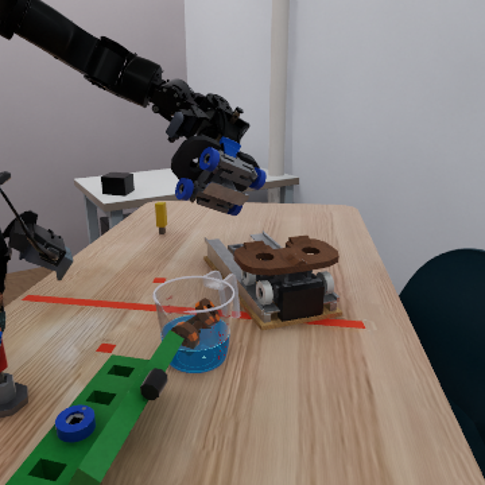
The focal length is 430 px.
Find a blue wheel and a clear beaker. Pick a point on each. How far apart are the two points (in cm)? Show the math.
Blue wheel: pixel (82, 423), depth ≈ 35.4 cm
Clear beaker: pixel (173, 310), depth ≈ 52.4 cm
Difference across the image ≈ 9.1 cm
Depth difference = 52.4 - 35.4 = 17.0 cm
Total distance = √(difference across the image² + depth difference²) = √(9.1² + 17.0²) = 19.3 cm
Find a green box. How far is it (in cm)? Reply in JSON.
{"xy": [57, 461], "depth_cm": 33.3}
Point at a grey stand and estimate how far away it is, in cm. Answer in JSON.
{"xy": [16, 394], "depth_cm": 44.5}
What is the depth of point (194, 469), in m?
0.36
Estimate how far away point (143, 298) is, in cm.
66.4
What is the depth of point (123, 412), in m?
0.33
